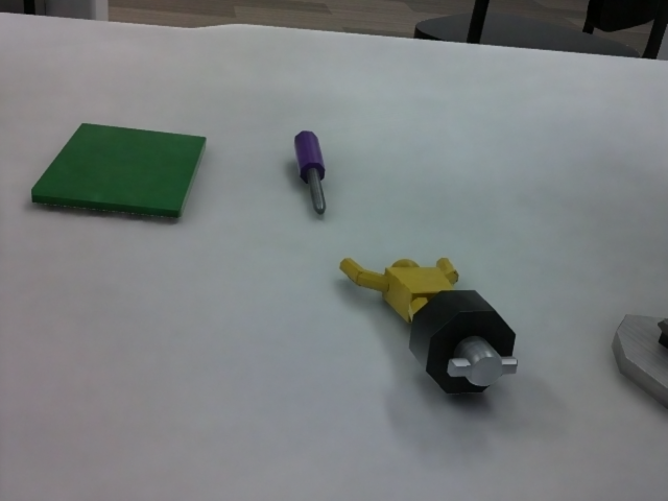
distance between the purple cylinder @ column 303, row 148 and the panel @ column 123, row 187 (cm):
7.8
point column 133, row 260 ↔ point column 26, row 256 distance (cm):
3.2
the panel @ column 123, row 187 depth estimate (cm):
29.0
camera range to the purple cylinder @ column 303, row 148 (cm):
33.1
point column 505, row 25 z-depth (cm):
200.3
camera range to point column 195, row 82 (cm):
42.4
more distant of point column 149, row 127 / point column 401, row 378:
point column 149, row 127
